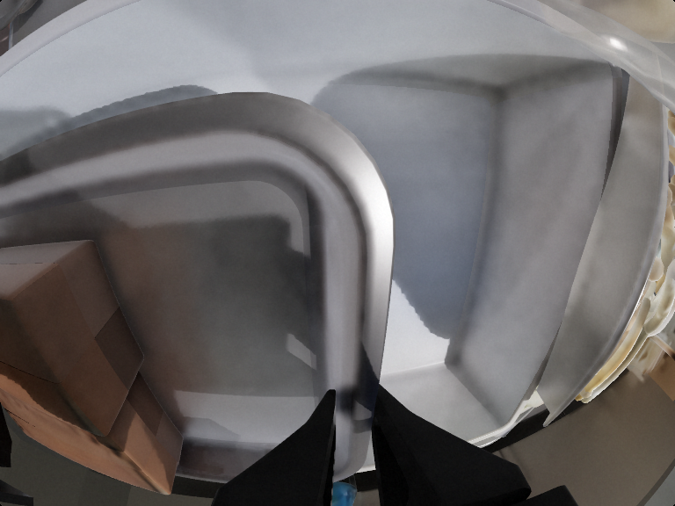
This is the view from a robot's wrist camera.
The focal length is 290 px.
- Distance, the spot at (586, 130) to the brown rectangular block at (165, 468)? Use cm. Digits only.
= 26.2
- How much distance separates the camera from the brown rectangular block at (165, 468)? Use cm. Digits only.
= 9.7
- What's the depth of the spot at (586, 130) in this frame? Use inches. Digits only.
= 3.7
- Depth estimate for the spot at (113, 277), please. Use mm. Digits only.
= 87
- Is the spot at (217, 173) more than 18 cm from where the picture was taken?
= No
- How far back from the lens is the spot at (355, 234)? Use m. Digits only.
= 0.069
